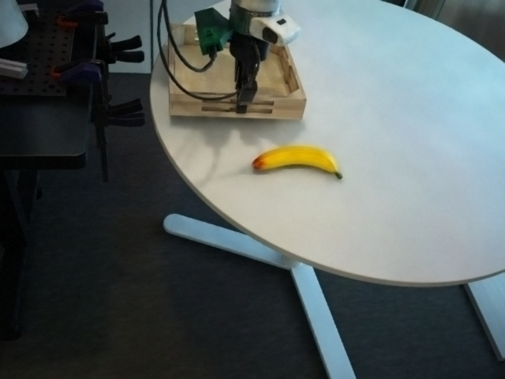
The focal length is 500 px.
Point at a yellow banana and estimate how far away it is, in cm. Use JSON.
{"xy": [310, 153], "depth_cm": 100.0}
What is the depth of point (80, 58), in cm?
106.1
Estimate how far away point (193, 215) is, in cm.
183.7
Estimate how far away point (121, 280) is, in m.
1.625
